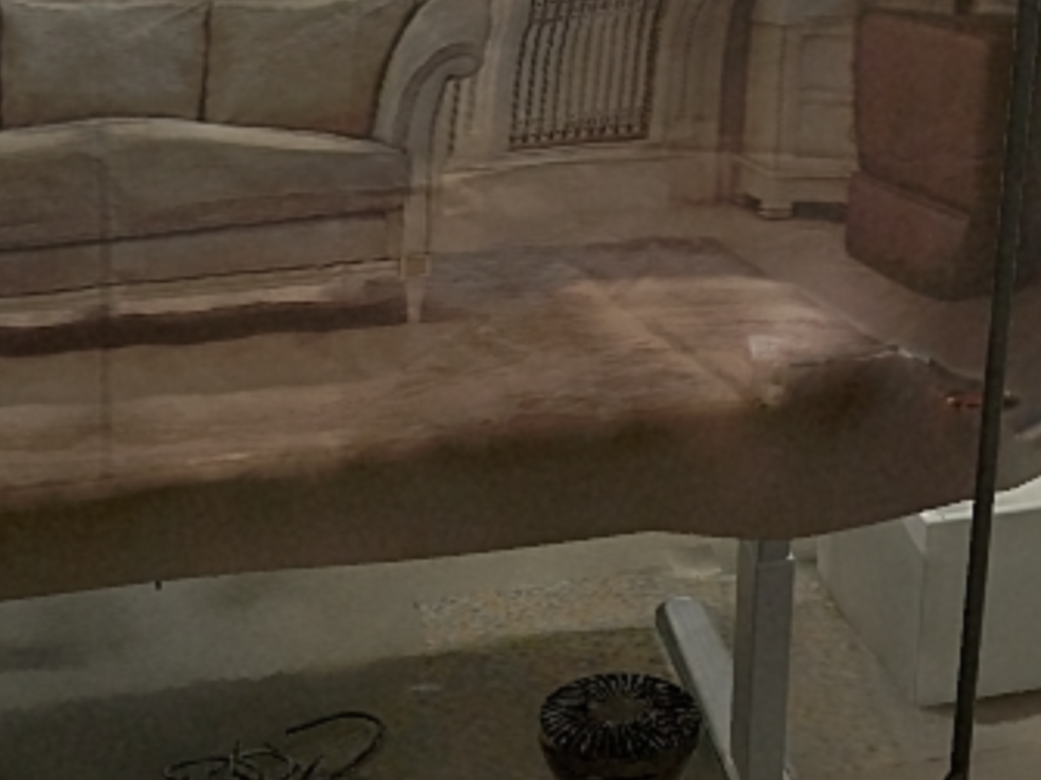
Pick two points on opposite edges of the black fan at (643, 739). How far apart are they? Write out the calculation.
Actual size ≈ 20.3 cm
Endpoints: (537, 739), (702, 739)
Size in the image = 702 − 537 = 165 px
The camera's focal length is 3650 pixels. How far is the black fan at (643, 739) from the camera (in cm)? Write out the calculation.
Distance from the camera = focal length × actual size / size in the image = 3650 × 20.3 / 165 = 449.1 cm
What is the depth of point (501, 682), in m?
4.717
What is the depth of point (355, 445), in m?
3.659
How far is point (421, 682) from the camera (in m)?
4.715
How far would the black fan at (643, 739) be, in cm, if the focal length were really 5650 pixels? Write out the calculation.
Distance from the camera = focal length × actual size / size in the image = 5650 × 20.3 / 165 = 695.1 cm
